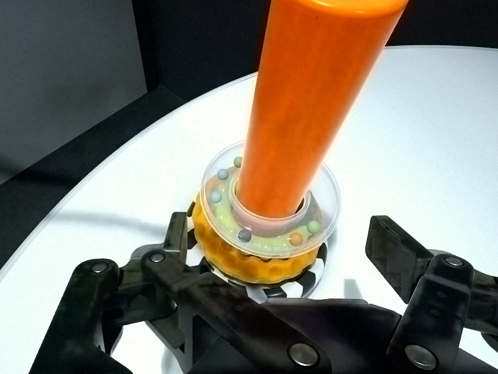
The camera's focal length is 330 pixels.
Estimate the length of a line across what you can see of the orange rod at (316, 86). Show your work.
Physical span ≈ 3.8 cm
Edges: (260, 57), (352, 106)
Span in the image = √((352 - 260)² + (106 - 57)²) = 104 px
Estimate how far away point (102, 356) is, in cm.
7.5
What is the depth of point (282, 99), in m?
0.119
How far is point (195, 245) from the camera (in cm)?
22.7
